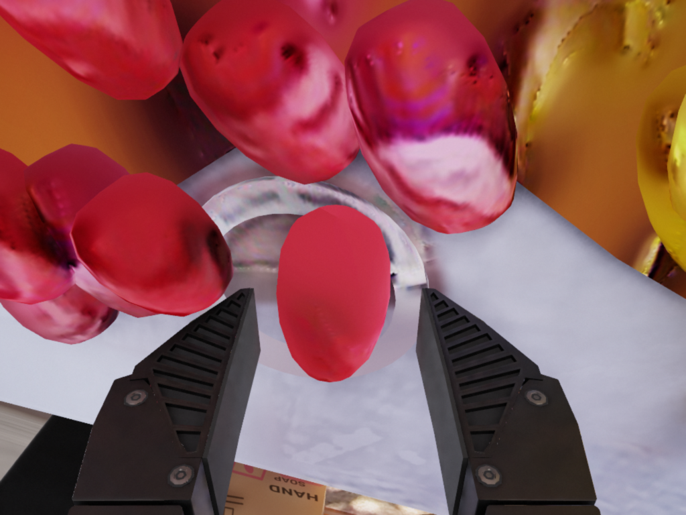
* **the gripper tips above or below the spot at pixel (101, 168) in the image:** below
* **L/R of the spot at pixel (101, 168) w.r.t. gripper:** left
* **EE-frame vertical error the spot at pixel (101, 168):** 0.050 m up
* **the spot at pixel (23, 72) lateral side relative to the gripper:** left
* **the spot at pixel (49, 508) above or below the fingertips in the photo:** below
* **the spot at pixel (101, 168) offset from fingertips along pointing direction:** 0.009 m
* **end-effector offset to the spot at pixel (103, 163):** 0.075 m left / 0.051 m up / 0.012 m forward
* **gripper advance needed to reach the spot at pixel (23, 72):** 0.021 m
